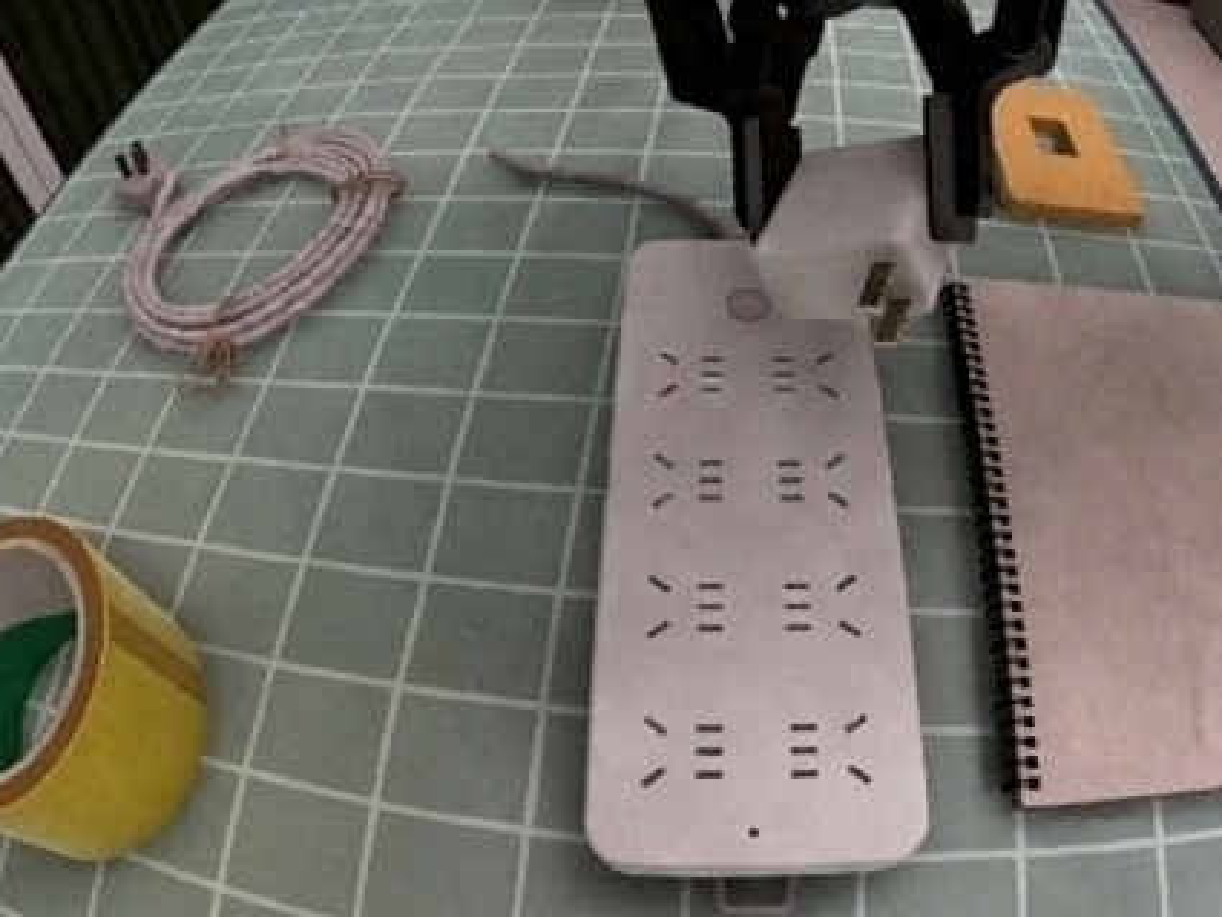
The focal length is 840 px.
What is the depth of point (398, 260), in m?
0.359
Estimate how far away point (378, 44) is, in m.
0.490
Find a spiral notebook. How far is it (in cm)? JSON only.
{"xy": [1157, 599], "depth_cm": 24.8}
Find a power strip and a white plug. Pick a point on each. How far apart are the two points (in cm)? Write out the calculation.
Power strip: at (795, 651), depth ~ 22.4 cm
White plug: at (832, 214), depth ~ 21.1 cm
Difference across the image ~ 11.7 cm
Depth difference = 22.4 - 21.1 = 1.3 cm
Total distance = sqrt(difference across the image**2 + depth difference**2) = sqrt(11.7**2 + 1.3**2) = 11.8 cm
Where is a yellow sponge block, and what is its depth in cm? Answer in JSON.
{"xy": [1056, 196], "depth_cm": 37.0}
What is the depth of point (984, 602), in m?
0.261
